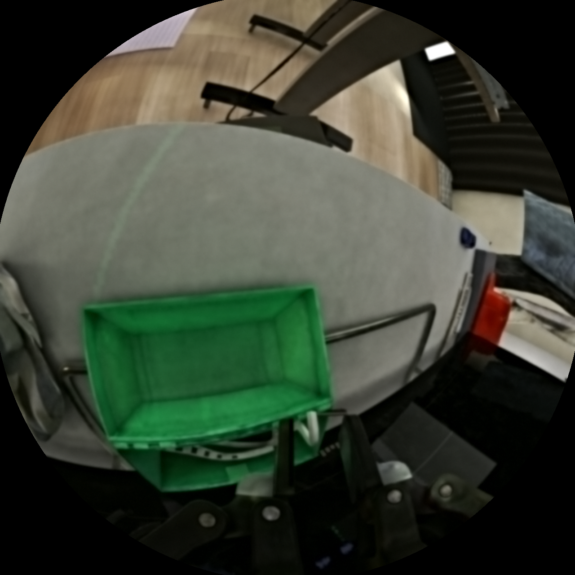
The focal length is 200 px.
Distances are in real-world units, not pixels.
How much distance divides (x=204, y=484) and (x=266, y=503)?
0.125 meters

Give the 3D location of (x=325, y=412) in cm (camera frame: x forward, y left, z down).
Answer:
(10.9, -2.4, 7.8)

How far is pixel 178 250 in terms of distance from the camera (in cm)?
10.9

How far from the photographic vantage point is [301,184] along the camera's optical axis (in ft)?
0.425

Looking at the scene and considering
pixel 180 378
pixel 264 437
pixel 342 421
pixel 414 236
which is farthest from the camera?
pixel 414 236

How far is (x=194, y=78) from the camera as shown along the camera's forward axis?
412mm

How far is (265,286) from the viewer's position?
0.460ft

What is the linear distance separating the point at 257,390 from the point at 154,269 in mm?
99

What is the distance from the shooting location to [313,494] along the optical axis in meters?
0.100

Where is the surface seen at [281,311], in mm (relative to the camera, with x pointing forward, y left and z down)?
(133, 4, 16)

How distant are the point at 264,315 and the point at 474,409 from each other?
0.303m

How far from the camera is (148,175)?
0.285 feet

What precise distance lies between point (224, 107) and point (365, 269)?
78.8cm

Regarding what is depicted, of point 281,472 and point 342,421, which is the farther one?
point 342,421

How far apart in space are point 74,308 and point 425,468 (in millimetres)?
316

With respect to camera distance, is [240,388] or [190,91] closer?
[240,388]

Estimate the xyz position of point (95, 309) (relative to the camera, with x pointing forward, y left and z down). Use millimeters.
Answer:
(71, 99, 11)

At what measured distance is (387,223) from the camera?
0.176 meters

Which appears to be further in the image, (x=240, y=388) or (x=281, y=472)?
(x=240, y=388)

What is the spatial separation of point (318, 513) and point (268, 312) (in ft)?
0.543

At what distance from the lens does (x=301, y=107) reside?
48.0 cm

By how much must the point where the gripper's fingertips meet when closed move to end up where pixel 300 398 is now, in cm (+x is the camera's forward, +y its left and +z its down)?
(3.9, 0.5, 0.6)

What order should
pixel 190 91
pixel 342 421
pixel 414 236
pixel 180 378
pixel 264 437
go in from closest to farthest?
1. pixel 342 421
2. pixel 180 378
3. pixel 264 437
4. pixel 414 236
5. pixel 190 91

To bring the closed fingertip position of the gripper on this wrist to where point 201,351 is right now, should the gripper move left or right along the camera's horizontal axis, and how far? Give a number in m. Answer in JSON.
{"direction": "left", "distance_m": 0.066}

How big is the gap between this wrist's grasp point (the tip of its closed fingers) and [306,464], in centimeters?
10.6

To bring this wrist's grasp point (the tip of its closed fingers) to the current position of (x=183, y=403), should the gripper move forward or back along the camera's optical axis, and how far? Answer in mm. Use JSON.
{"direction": "forward", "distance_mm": 20}

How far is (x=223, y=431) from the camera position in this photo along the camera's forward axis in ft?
0.270
